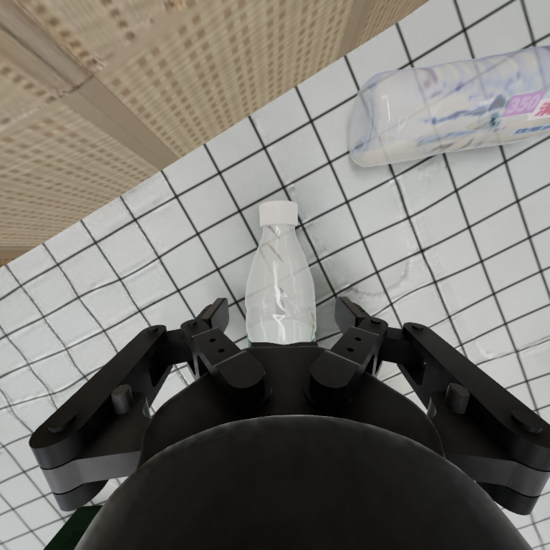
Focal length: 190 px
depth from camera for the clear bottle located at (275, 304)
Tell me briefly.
About 133 millimeters.
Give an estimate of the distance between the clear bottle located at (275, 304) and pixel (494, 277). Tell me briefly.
Approximately 230 millimeters.
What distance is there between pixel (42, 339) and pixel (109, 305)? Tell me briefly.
Estimated: 89 millimeters.
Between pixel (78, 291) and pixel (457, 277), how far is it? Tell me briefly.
394 millimeters or so.
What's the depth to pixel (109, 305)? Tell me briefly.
Estimated at 198 millimeters.
